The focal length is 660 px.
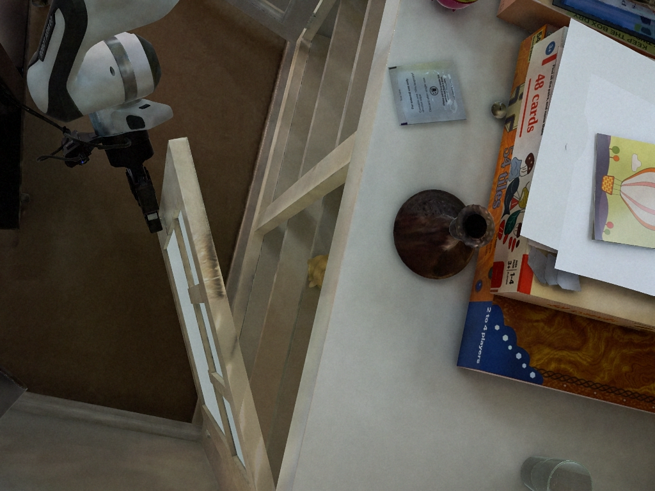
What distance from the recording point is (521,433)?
0.702 m

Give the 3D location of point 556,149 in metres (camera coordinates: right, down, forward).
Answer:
(0.212, -0.089, 0.607)

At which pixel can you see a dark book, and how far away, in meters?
(644, 38), 0.723 meters

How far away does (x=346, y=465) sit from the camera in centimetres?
65.0

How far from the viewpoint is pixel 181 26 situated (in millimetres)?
1723

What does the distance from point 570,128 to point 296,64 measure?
1188mm

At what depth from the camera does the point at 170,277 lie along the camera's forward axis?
1491 millimetres

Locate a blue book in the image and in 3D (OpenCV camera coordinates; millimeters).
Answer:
[590, 7], at (282, -255, 705)

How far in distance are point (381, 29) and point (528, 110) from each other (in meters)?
0.206

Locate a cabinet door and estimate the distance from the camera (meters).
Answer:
(211, 339), 0.926 meters

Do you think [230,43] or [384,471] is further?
[230,43]

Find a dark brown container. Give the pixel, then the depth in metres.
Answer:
(450,224), 0.641 metres

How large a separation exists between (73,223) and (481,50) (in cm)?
118.7

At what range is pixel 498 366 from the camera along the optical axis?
25.42 inches

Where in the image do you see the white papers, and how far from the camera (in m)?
(570,133), 0.613 m

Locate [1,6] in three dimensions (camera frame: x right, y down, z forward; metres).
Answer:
(-0.736, -0.539, 1.483)

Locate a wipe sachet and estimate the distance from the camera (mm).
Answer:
(432, 80), 711 mm

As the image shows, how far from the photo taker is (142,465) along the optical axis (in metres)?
1.208

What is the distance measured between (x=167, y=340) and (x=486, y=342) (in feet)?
3.747

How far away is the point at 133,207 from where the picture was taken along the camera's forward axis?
1645 mm

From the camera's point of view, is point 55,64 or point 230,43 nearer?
point 55,64

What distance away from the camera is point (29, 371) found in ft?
5.070

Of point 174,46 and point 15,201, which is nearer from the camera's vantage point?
point 15,201
